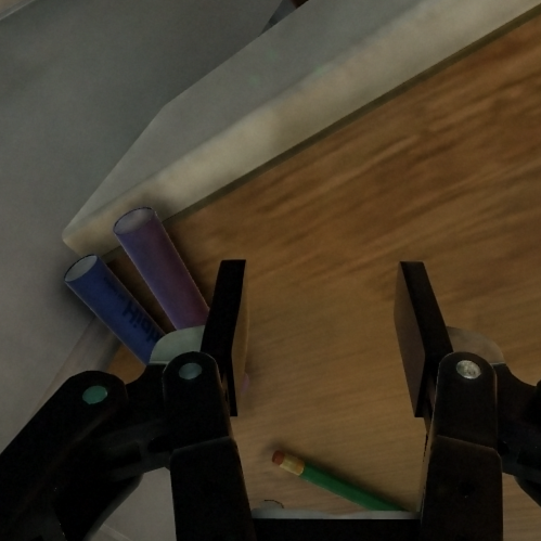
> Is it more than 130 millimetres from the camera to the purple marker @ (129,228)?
Yes.
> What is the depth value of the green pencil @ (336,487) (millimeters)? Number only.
361
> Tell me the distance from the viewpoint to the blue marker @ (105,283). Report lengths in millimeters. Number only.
260
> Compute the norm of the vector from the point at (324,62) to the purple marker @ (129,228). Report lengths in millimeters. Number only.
103
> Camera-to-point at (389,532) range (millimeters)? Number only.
92
